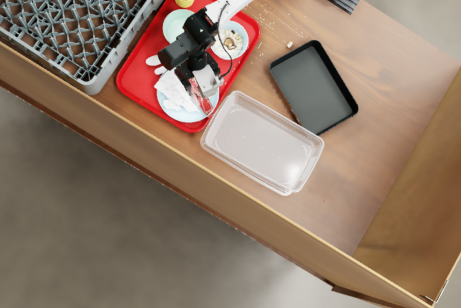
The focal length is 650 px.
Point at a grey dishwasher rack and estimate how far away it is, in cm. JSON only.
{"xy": [116, 54], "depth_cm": 188.6}
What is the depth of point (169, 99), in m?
1.93
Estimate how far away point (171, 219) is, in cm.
266.7
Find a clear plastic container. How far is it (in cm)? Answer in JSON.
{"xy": [221, 131], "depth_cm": 195.5}
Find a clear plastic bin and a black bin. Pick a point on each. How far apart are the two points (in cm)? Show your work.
Clear plastic bin: at (264, 147), depth: about 196.8 cm
Black bin: at (319, 89), depth: about 202.0 cm
Difference in the image plane: about 25.0 cm
Depth difference = 202.0 - 196.8 = 5.2 cm
Total distance = sqrt(difference in the image plane^2 + depth difference^2) = sqrt(25.0^2 + 5.2^2) = 25.5 cm
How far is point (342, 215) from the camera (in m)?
1.99
